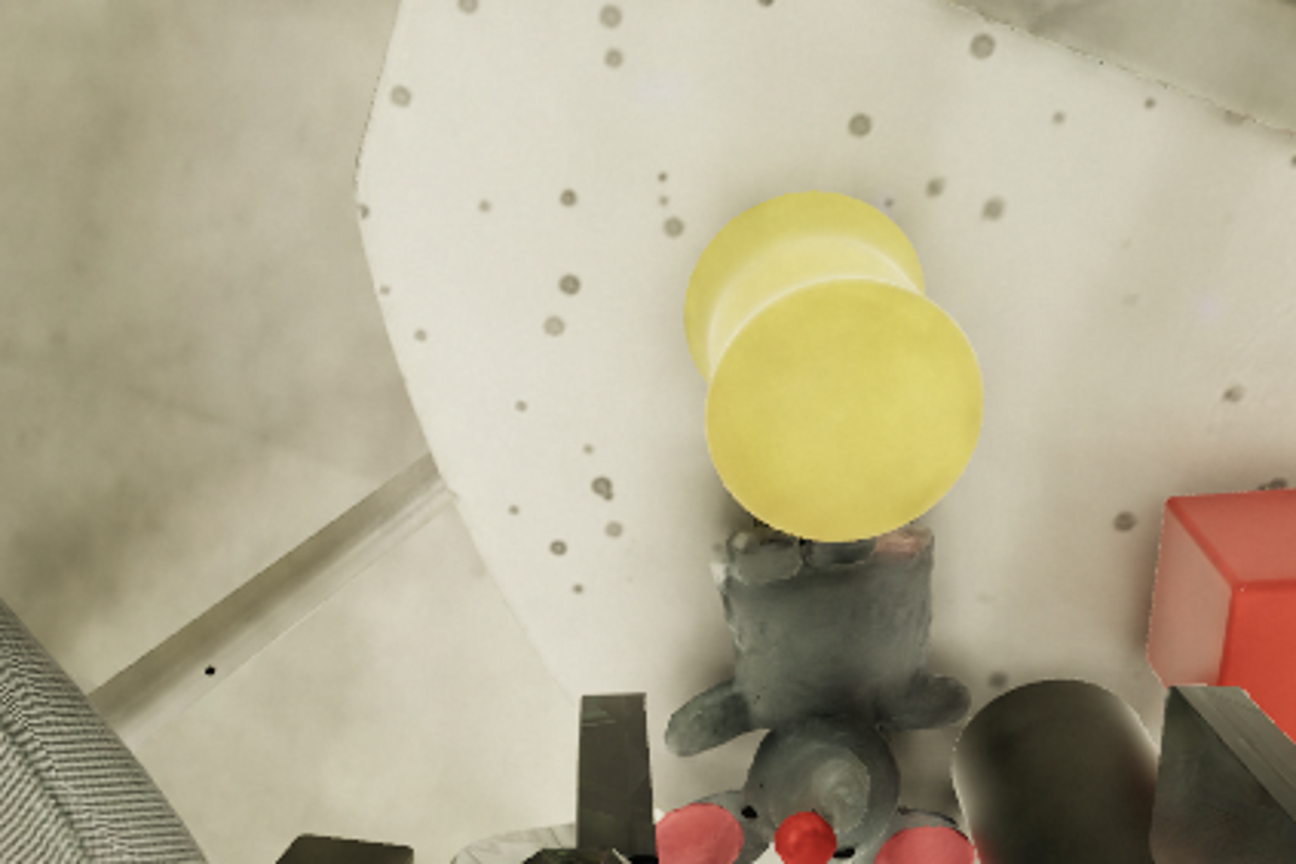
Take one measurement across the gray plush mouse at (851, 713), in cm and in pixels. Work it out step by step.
Physical size ≈ 4.4 cm
Edge pixels: (689, 700), (959, 723)
Size in the image = √((959 - 689)² + (723 - 700)²) = 271 px
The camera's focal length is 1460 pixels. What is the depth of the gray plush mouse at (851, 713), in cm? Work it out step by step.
Depth = focal length · physical size / size in the image = 1460 · 4.4 / 271 = 23.7 cm
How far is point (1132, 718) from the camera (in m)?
0.230
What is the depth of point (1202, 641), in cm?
20.8
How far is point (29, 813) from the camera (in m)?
0.391
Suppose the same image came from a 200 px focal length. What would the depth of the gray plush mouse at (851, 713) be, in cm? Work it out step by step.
Depth = focal length · physical size / size in the image = 200 · 4.4 / 271 = 3.2 cm
